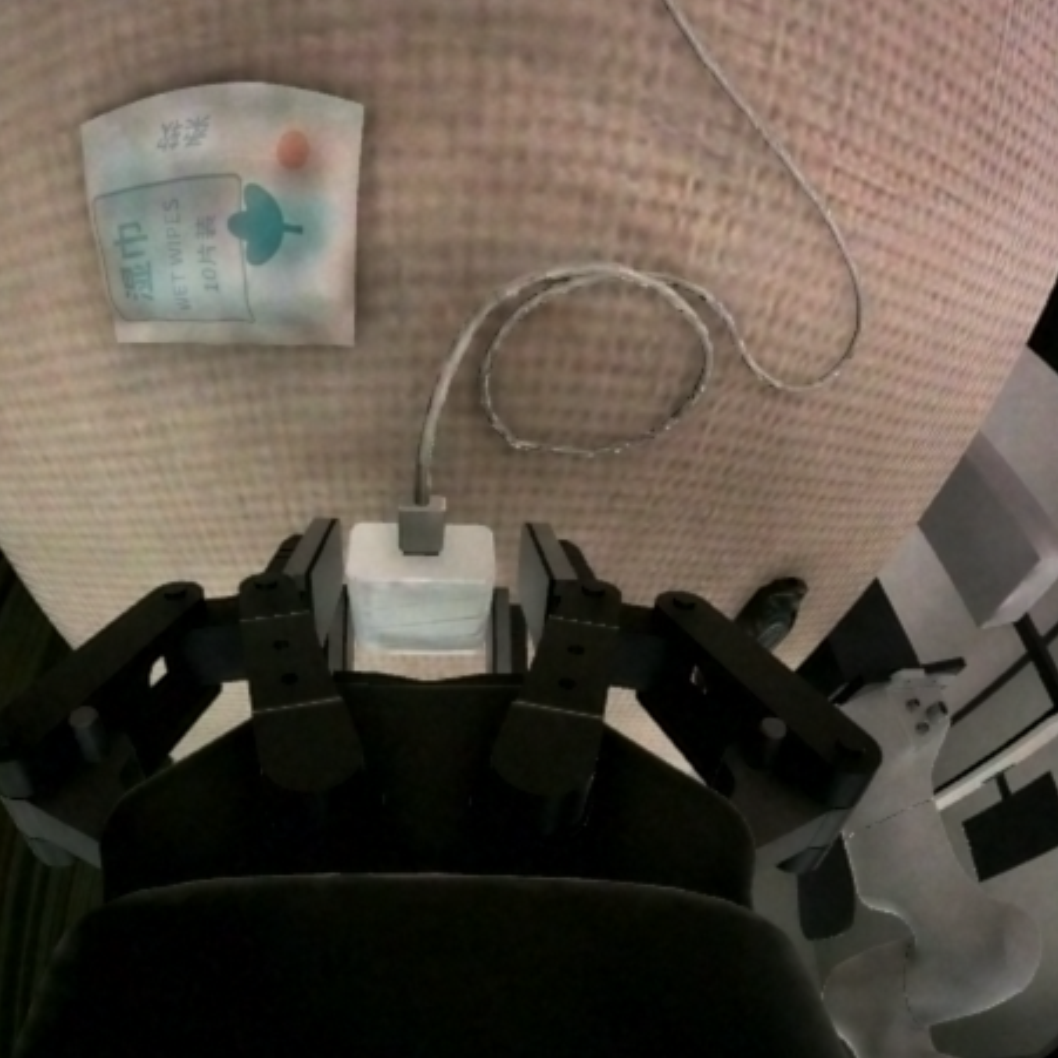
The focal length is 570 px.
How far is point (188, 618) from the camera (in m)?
0.099
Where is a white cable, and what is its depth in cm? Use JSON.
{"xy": [449, 367], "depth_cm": 15.1}
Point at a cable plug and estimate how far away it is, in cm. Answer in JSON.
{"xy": [416, 533], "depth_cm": 18.9}
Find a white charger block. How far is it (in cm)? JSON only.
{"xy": [383, 597], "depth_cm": 19.6}
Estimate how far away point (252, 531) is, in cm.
28.1
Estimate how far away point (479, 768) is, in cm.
6.9
